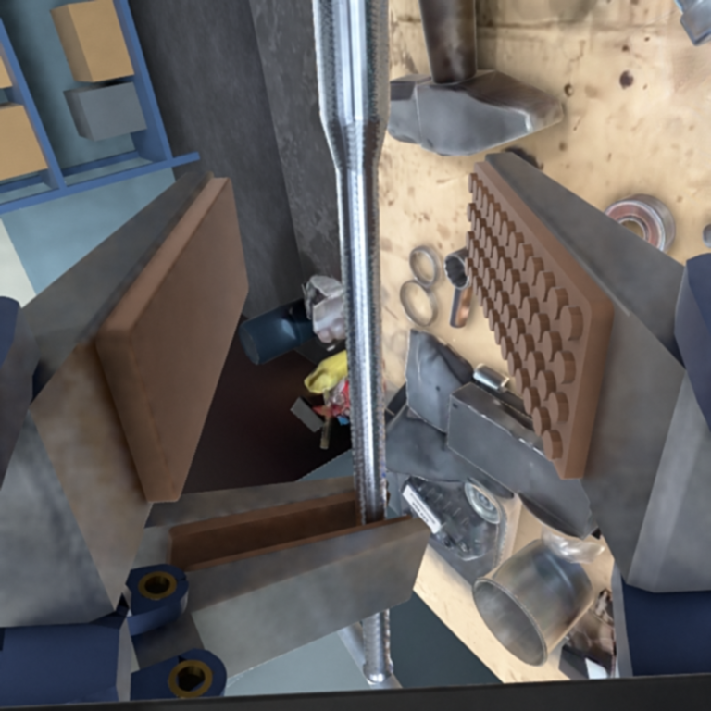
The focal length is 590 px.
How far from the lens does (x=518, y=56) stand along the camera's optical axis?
1.161 feet

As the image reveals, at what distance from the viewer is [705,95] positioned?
11.04 inches

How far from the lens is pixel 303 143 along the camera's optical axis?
1.890 meters

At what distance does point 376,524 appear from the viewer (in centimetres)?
13.1

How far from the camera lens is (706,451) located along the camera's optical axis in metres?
0.042

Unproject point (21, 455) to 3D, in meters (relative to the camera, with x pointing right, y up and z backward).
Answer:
(-0.023, -0.007, -0.041)

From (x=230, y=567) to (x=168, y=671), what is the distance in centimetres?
2.7

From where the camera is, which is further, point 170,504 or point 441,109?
point 441,109

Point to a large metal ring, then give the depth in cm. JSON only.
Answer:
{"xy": [434, 318], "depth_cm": 52.6}

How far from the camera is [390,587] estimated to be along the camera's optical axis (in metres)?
0.133

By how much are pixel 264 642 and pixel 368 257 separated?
7.6 cm

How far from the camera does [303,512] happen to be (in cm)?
13.1

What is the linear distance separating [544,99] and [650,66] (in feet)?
0.189

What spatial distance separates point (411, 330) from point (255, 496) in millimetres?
445

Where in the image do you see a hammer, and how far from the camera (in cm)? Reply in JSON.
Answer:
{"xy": [442, 116], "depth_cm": 37.2}

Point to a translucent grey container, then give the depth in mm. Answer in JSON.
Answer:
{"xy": [563, 592], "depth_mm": 485}

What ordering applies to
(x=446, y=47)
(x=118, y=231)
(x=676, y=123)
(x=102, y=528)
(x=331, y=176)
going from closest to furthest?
(x=102, y=528), (x=118, y=231), (x=676, y=123), (x=446, y=47), (x=331, y=176)

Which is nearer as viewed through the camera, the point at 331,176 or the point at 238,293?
the point at 238,293

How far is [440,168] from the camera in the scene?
17.64 inches

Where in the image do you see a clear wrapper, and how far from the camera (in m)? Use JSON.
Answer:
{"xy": [586, 549], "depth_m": 0.468}

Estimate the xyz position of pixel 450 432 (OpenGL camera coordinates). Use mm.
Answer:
(78, -63, -482)
